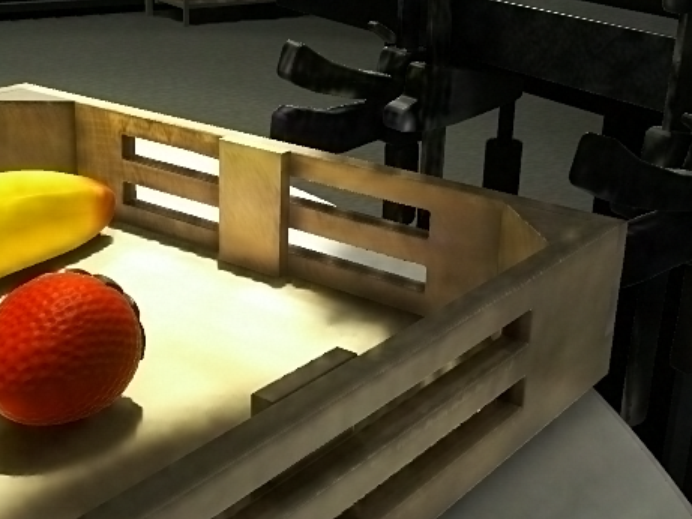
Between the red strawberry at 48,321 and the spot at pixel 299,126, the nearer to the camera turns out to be the red strawberry at 48,321.
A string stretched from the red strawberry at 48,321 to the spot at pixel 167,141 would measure 165 millimetres.
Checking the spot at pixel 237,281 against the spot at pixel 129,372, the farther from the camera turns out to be the spot at pixel 237,281.
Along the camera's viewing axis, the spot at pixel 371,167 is 392 millimetres out.
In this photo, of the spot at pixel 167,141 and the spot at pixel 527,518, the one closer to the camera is the spot at pixel 527,518.
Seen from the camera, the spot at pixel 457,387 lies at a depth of 281 millimetres.
